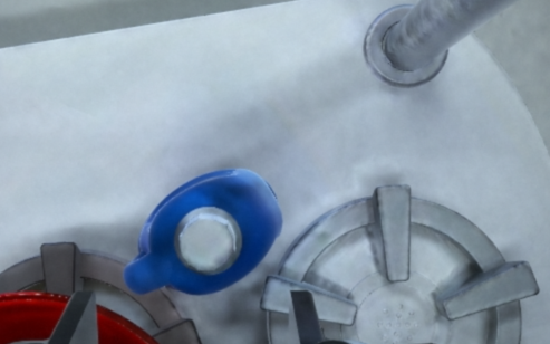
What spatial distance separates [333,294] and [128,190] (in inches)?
4.70

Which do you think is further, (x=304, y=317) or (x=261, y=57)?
(x=261, y=57)

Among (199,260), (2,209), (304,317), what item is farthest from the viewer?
(2,209)

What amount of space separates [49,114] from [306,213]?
14.6 cm

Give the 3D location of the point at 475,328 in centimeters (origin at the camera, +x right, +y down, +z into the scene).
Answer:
(10.5, 8.2, 37.9)

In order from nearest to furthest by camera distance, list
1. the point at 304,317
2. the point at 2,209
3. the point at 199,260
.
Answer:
the point at 304,317 → the point at 199,260 → the point at 2,209

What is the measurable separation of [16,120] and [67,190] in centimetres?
4.6

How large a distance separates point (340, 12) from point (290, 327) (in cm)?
22.1

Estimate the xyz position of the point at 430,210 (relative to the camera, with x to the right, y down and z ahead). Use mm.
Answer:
(80, 20, 373)

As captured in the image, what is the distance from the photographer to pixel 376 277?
0.37 meters

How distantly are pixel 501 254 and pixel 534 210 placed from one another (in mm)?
29

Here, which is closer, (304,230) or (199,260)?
(199,260)

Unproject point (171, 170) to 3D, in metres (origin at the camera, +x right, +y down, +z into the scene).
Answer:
(-0.055, -0.001, 0.377)

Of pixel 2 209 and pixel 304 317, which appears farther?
pixel 2 209

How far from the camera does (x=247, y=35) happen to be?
1.248 feet

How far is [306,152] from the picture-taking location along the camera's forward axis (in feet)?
1.25

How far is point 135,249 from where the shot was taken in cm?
37.5

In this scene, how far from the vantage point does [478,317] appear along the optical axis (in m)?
0.38

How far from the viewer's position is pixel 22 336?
33.4cm

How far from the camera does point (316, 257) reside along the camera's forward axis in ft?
1.21

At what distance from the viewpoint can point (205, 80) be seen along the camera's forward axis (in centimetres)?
37.9

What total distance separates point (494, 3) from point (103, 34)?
0.21m

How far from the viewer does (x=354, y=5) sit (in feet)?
1.26
